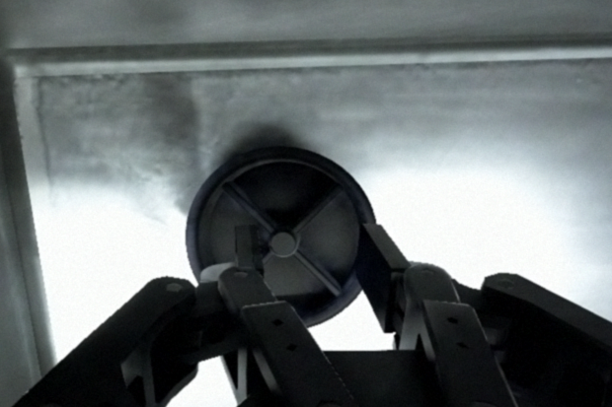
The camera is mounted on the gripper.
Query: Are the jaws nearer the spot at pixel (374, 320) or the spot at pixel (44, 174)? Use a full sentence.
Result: Weighing the spot at pixel (374, 320) against the spot at pixel (44, 174), the one closer to the hand is the spot at pixel (374, 320).
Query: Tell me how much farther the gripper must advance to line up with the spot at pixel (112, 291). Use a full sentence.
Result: Along the gripper's pointing direction, the spot at pixel (112, 291) lies ahead of the fingertips by 1.6 inches.
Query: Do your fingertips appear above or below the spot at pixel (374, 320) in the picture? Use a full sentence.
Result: The fingertips appear above the spot at pixel (374, 320) in the picture.
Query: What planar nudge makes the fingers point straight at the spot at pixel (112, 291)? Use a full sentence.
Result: The gripper is lined up with the spot at pixel (112, 291) once it moves 3.3 inches to the left and 1.5 inches down.
